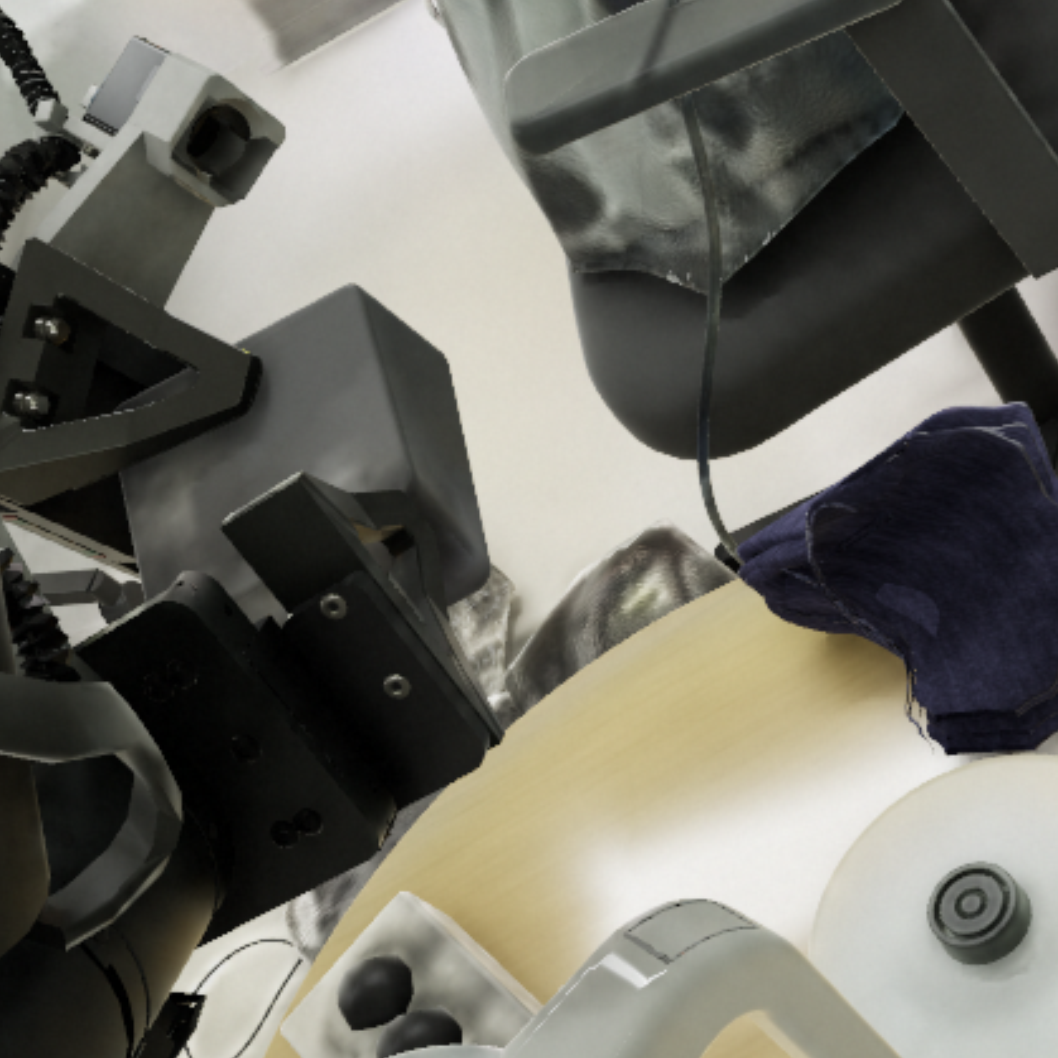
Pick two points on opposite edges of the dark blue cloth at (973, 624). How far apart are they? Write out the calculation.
Physical span ≈ 12.8 cm
Endpoints: (864, 462), (1049, 736)
Span in the image = √((1049 - 864)² + (736 - 462)²) = 331 px
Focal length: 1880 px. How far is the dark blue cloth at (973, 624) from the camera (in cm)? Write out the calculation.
Distance from the camera = focal length × physical span / span in the image = 1880 × 12.8 / 331 = 72.7 cm
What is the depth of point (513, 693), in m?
1.853
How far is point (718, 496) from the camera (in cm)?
197.8
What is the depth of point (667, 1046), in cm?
44.8
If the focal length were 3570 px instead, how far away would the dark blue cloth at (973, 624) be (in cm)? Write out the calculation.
Distance from the camera = focal length × physical span / span in the image = 3570 × 12.8 / 331 = 138.1 cm
